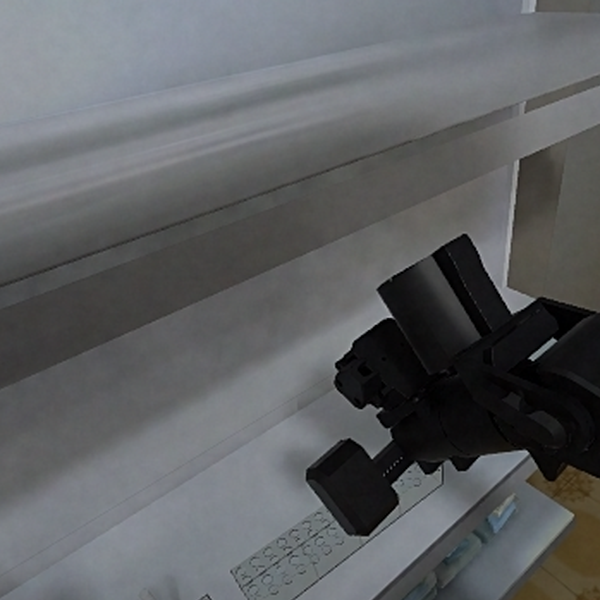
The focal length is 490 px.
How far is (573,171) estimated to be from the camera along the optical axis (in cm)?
139.3

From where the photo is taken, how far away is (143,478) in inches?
28.21

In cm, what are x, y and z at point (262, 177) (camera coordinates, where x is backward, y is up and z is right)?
(-29.6, 6.3, -1.6)

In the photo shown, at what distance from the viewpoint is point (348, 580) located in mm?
558

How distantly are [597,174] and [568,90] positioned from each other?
1.785 ft

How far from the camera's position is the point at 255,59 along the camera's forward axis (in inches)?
24.45

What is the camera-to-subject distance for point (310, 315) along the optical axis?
789 millimetres

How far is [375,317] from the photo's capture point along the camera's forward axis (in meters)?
0.876

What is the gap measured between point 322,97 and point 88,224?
261 millimetres

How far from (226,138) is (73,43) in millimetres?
237

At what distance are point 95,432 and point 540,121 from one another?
60.6 cm

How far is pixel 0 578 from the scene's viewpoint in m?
0.648

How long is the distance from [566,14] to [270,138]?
654 millimetres

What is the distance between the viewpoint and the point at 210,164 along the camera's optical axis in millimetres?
332

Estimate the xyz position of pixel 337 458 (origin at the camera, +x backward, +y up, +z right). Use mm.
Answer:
(-321, -110, 28)

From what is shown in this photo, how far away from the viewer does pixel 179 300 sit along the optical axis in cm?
25.7

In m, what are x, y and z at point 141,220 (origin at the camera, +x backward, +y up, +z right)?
(-0.265, 0.034, -0.071)

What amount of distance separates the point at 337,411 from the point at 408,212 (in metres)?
0.358
